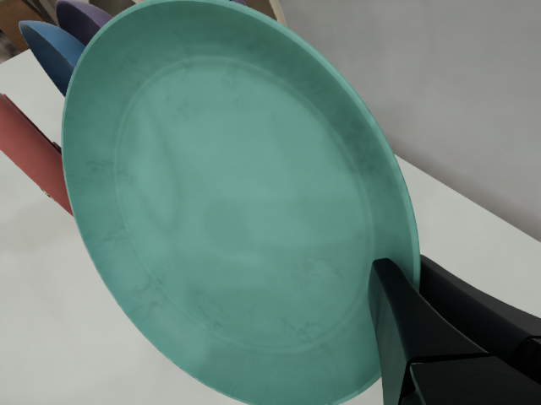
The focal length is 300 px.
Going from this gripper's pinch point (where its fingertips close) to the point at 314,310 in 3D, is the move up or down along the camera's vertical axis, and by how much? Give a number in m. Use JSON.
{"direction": "down", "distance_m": 0.024}

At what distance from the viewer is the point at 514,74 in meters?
0.25

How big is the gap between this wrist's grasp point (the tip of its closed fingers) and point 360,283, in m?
0.02

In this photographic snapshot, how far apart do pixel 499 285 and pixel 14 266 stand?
52.5cm

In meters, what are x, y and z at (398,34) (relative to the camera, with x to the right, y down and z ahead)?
(0.128, -0.169, 0.300)

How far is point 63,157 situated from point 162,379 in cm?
21.7

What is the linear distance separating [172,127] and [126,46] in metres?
0.04

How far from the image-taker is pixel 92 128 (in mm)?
173

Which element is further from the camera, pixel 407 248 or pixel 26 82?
pixel 26 82

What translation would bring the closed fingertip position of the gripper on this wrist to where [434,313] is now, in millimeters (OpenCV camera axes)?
(-7, -2, -42)

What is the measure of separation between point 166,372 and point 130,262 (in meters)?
0.14

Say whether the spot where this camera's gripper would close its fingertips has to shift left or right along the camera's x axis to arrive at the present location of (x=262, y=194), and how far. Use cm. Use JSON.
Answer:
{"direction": "left", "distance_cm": 5.2}

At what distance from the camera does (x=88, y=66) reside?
14.4 centimetres

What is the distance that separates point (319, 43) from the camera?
0.39 m

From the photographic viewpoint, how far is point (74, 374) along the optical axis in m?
0.29

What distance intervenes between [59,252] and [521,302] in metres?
0.49

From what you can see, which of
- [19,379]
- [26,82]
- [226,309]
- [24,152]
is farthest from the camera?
[26,82]

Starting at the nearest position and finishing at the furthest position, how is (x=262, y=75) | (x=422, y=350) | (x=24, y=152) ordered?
(x=422, y=350) → (x=262, y=75) → (x=24, y=152)

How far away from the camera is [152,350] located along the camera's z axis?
11.46 inches

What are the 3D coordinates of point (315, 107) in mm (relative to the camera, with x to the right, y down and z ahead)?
(17, -36, 115)

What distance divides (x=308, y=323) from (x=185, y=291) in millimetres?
87

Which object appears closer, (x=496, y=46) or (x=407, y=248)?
(x=407, y=248)

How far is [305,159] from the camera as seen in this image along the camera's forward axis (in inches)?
4.93

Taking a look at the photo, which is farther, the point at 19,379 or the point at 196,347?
the point at 19,379

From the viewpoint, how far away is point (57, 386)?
28.5 cm

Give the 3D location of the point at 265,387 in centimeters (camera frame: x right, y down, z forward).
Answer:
(-0.3, 10.3, 16.7)

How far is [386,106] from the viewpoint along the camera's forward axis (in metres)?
0.37
